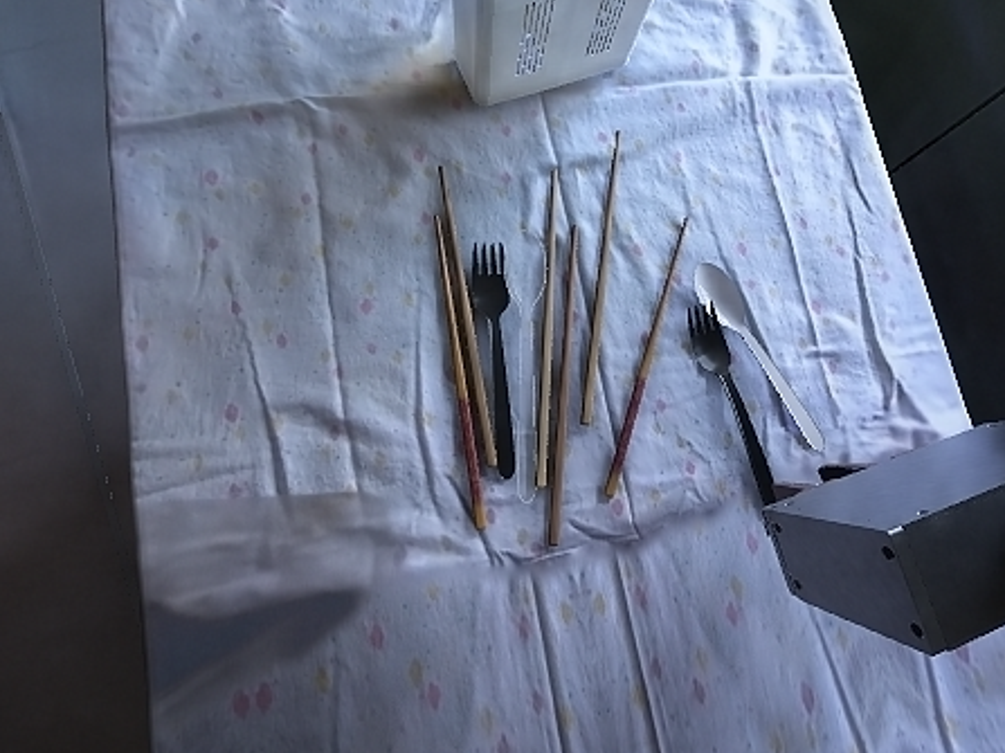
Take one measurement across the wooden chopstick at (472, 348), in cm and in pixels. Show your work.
Actual size ~ 23.2 cm
Edges: (442, 166), (492, 467)
Apparent size = sqrt((492 - 442)**2 + (467 - 166)**2) = 305 px
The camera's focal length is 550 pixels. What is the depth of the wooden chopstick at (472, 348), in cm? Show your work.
Distance from the camera = focal length * actual size / apparent size = 550 * 23.2 / 305 = 41.8 cm
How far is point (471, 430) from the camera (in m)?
0.387
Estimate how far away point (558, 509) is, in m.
0.384
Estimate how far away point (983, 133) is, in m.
0.712
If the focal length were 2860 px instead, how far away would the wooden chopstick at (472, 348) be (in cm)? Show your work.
Distance from the camera = focal length * actual size / apparent size = 2860 * 23.2 / 305 = 217.5 cm
